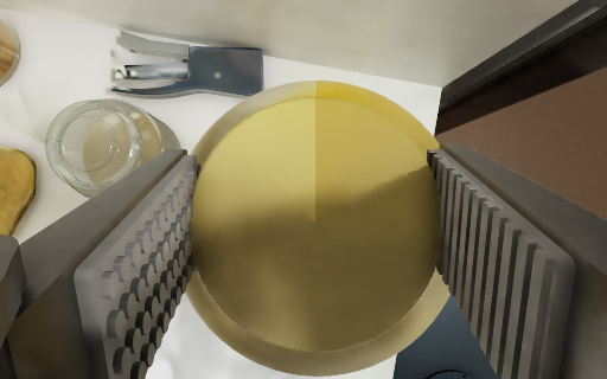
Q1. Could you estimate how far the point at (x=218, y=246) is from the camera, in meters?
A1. 0.094 meters

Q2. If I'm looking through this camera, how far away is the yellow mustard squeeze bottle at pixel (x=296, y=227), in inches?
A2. 3.7 inches

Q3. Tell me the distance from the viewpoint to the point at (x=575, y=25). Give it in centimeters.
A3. 39.8 centimeters

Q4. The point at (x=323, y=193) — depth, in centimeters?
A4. 9.4 centimeters

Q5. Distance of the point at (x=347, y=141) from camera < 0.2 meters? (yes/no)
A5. yes

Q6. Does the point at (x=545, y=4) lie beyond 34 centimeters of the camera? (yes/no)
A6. no

